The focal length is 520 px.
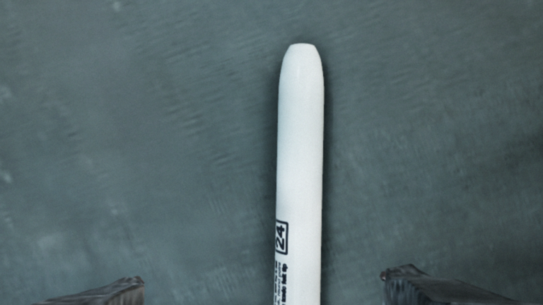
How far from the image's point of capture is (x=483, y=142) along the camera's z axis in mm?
136

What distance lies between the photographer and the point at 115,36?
13.5 cm

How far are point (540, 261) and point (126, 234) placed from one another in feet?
0.36

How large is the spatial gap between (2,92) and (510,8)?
0.13 m

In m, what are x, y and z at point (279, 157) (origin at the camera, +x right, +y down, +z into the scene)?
(0.002, 0.001, 0.128)

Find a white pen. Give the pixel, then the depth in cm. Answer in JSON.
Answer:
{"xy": [291, 251], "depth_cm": 12.7}

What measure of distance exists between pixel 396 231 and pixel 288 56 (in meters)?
0.05

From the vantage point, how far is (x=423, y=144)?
0.14 meters

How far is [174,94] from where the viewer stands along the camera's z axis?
0.14m

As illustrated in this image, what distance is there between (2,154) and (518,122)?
0.13 m

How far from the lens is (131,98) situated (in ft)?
0.45

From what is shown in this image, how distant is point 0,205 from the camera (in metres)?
0.14

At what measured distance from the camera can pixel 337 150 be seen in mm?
136

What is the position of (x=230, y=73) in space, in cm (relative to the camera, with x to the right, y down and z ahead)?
(-1.1, -2.0, 13.5)

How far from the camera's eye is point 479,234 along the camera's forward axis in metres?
0.14
